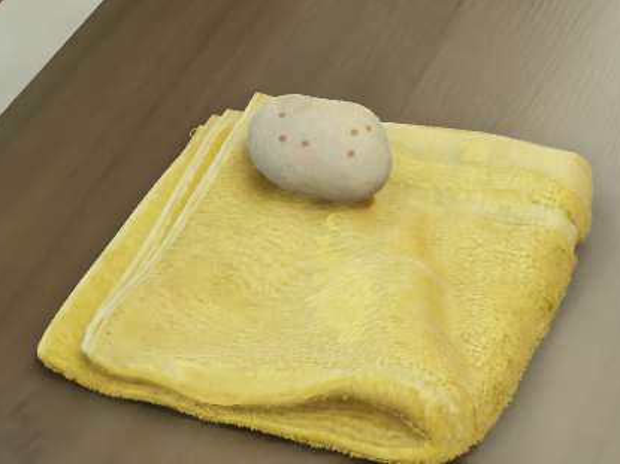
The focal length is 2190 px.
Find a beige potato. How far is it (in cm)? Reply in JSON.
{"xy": [281, 129], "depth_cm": 87.7}
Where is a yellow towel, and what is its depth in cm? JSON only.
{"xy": [256, 261], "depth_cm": 86.8}
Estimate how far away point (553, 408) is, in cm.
82.4
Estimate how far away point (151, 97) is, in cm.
97.6
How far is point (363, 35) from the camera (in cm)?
100.9
